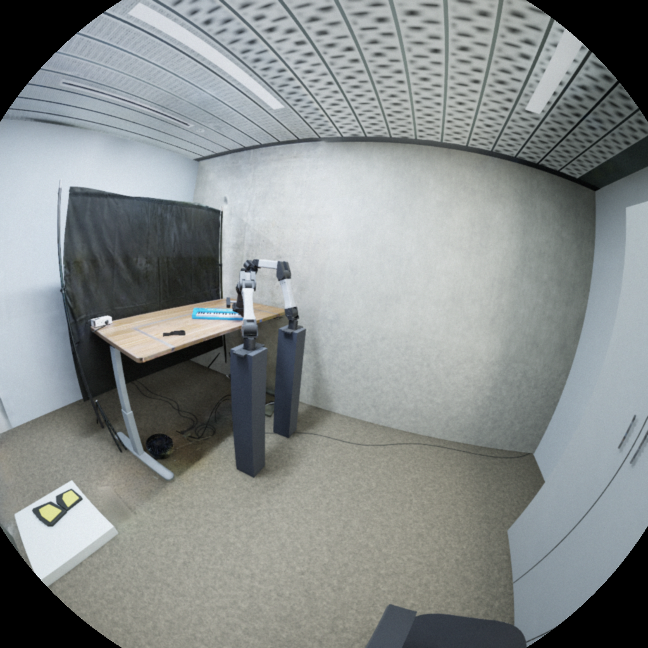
Query: From where this photo was taken, how far away is the white rectangular slab at x=84, y=502? I need it in m.
Result: 0.77
Query: Pick the nearer of point x=310, y=285 and the blue keyboard at x=207, y=311.
Result: blue keyboard at x=207, y=311
Query: What distance is point x=171, y=166 from the camera at? I need it in m.
Result: 2.13
Query: Is point x=175, y=66 nearer to the point the photo was taken from than point x=466, y=197? Write 1 for yes and 0 for no.
Result: 1
Query: Point x=243, y=278 vs point x=335, y=462, which is nearer the lens?
Result: point x=243, y=278
Query: From where this photo was taken, how far away is point x=328, y=247? I need it in m.
Result: 2.11
